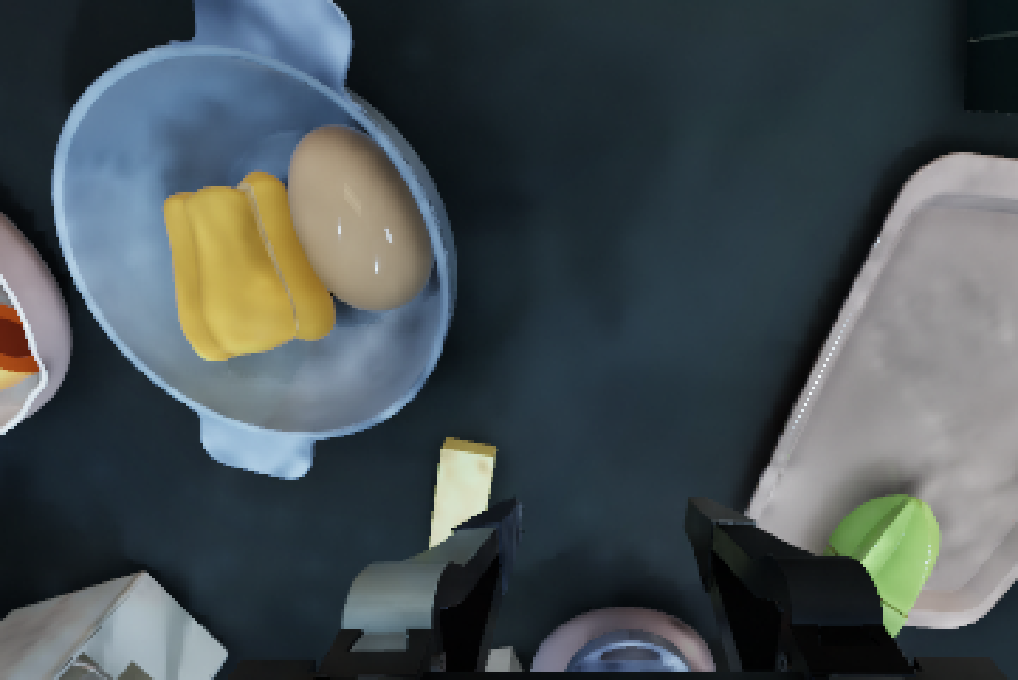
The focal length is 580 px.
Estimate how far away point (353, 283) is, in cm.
18.9
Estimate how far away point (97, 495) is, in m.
0.288
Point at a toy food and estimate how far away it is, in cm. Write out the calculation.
Position in the image: (246, 227)
Edge pixels: (222, 186), (266, 349)
Size in the image = √((266 − 222)² + (349 − 186)²) = 169 px
Actual size ≈ 5.4 cm
Depth = focal length × actual size ÷ size in the image = 580 × 5.4 ÷ 169 = 18.5 cm
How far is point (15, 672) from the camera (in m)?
0.261
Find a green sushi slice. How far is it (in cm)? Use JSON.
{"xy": [1016, 1], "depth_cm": 16.6}
